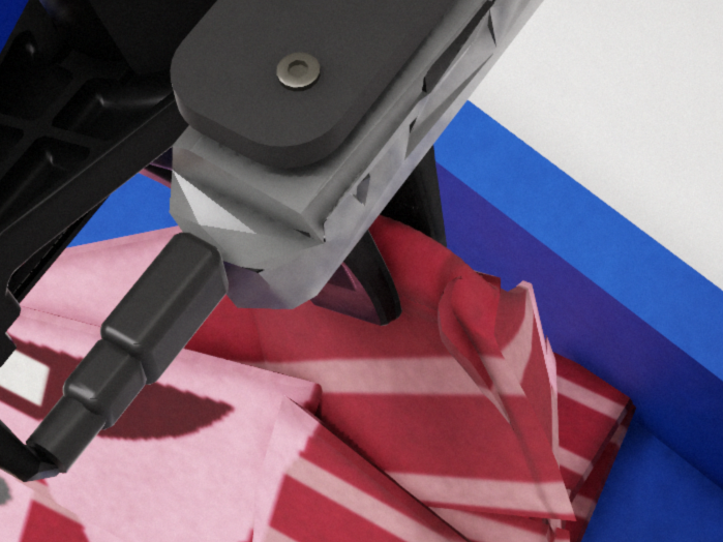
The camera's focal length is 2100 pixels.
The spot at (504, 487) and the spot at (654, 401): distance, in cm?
18.7 cm
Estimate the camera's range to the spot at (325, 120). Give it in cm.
27.3 cm
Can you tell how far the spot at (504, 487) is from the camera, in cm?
45.4 cm
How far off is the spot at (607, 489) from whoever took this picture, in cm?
64.6 cm
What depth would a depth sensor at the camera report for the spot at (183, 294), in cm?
27.3 cm
